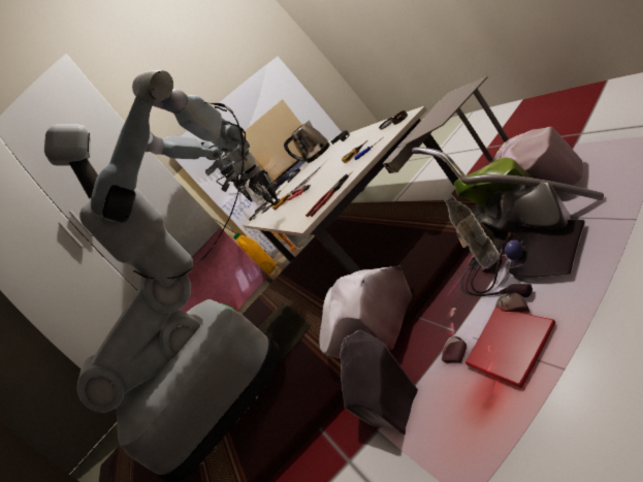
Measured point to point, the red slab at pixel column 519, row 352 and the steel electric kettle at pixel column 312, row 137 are 57.4 inches apart.
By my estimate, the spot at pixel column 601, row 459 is 17.9 inches from the camera.
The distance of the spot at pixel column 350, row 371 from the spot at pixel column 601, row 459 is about 22.5 inches.
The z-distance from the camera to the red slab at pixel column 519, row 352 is 28.5 inches.
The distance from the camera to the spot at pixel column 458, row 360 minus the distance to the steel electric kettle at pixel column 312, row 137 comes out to -42.2 inches.
